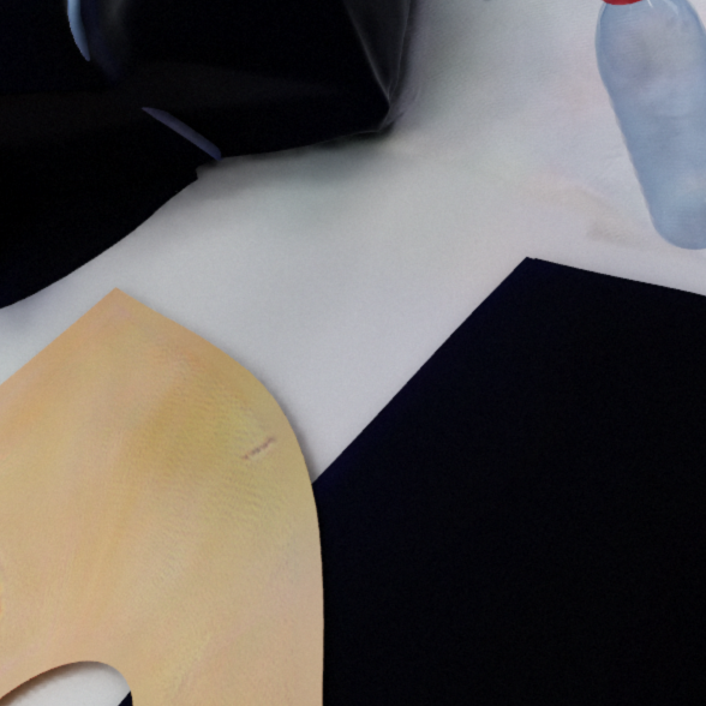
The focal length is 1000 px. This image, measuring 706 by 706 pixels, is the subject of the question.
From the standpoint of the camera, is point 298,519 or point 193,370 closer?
point 298,519

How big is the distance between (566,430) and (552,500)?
0.05 metres

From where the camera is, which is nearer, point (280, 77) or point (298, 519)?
point (298, 519)

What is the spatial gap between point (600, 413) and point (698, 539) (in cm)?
10.3

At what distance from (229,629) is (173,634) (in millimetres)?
42

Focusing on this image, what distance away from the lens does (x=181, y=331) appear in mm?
835

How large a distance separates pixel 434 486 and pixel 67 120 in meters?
0.50

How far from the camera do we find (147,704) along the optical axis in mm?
651

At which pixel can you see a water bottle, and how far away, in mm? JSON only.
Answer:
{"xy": [665, 96], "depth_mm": 545}

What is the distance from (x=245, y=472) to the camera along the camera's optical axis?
718 millimetres

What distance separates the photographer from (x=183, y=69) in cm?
80.0

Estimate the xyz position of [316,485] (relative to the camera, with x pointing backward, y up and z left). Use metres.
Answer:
(-0.686, -0.087, 0.022)

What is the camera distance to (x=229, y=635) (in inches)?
25.56

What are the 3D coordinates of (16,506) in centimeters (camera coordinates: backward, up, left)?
(-81.0, -11.3, 25.1)

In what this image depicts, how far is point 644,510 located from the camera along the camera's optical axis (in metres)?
0.57

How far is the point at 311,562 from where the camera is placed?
65.0cm

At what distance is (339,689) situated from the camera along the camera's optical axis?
598 mm

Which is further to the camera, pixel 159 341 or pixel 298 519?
pixel 159 341
